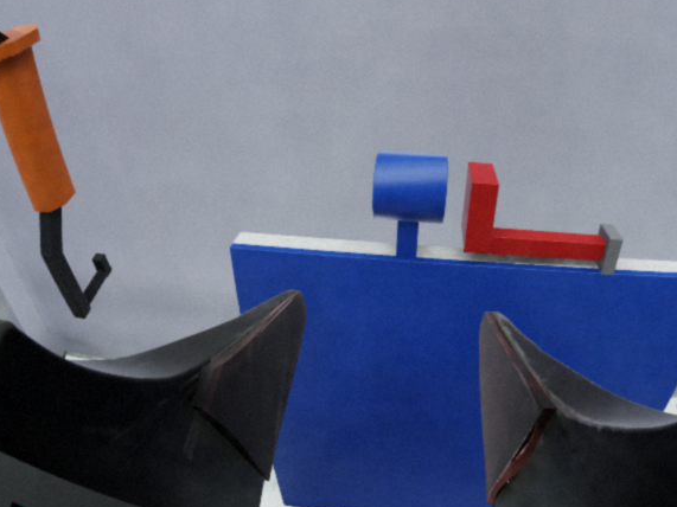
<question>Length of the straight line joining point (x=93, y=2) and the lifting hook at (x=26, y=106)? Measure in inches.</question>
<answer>Around 11 inches, point to point.</answer>
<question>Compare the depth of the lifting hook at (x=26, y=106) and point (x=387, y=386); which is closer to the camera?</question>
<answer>The lifting hook at (x=26, y=106) is closer to the camera.</answer>
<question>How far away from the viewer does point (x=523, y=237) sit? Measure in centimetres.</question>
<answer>Depth: 18 centimetres.</answer>
